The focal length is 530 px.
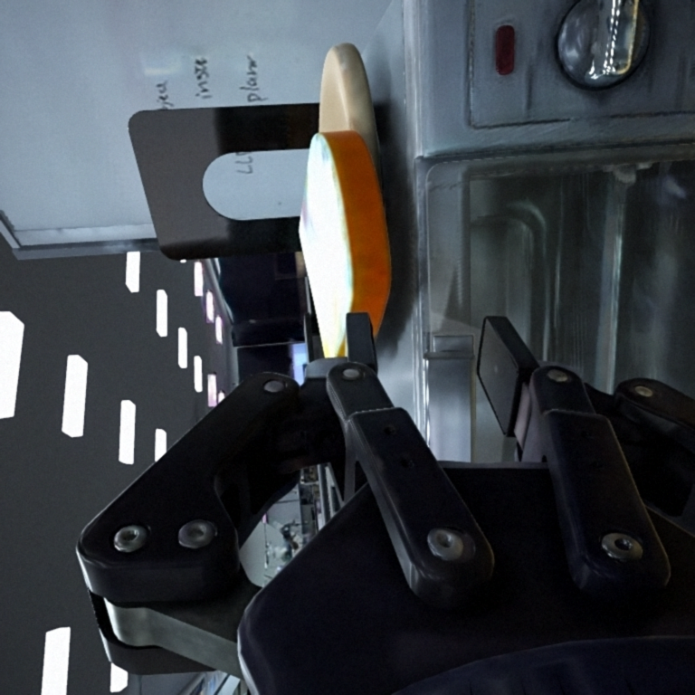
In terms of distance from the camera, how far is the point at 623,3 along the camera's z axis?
0.195 metres

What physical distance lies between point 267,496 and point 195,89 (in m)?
1.112

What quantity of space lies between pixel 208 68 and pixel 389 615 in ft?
3.728

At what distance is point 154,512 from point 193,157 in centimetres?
35.0

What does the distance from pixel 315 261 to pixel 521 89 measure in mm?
146

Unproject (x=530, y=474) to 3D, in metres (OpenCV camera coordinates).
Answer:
(0.035, 0.024, 0.100)

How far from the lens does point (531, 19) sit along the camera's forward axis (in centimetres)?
21.8

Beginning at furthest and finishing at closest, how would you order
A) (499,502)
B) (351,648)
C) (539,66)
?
(539,66) → (499,502) → (351,648)

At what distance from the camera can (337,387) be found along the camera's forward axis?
0.397 feet

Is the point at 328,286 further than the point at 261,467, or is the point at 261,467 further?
the point at 328,286

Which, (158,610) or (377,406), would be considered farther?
(377,406)

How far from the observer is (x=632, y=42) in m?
0.197

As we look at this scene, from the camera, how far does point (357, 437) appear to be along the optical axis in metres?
0.100

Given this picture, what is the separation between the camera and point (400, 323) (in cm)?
30.5

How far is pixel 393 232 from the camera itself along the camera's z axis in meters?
0.301

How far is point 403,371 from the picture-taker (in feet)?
1.015

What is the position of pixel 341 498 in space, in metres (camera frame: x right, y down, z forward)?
(-0.001, 0.035, 0.121)
